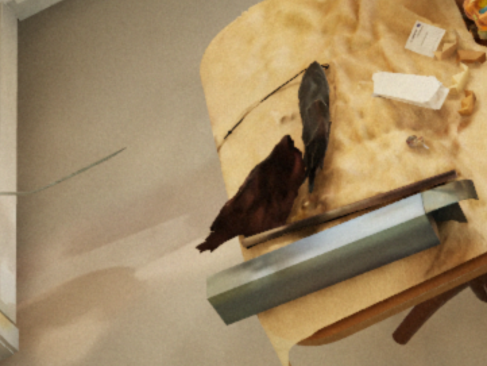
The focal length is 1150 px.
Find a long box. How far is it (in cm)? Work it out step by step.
Pixel: (339, 242)
Edge pixels: (334, 226), (353, 276)
Span in pixels = √((353 - 334)² + (276 - 226)²) = 53 px
Actual span ≈ 9.7 cm
Distance = focal length · actual span / span in pixels = 1150 · 9.7 / 53 = 210.5 cm
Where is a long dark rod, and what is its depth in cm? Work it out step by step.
Pixel: (325, 216)
Edge pixels: (241, 244), (457, 172)
Span in pixels = √((457 - 241)² + (244 - 172)²) = 228 px
Actual span ≈ 44.2 cm
Distance = focal length · actual span / span in pixels = 1150 · 44.2 / 228 = 222.9 cm
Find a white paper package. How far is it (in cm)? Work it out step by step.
Pixel: (398, 83)
Edge pixels: (406, 102), (412, 74)
Span in pixels = √((412 - 406)² + (102 - 74)²) = 29 px
Actual span ≈ 5.8 cm
Distance = focal length · actual span / span in pixels = 1150 · 5.8 / 29 = 230.0 cm
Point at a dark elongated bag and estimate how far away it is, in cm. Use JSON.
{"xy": [317, 106], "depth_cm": 231.5}
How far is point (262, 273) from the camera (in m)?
2.085
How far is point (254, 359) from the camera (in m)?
3.072
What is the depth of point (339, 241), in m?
2.058
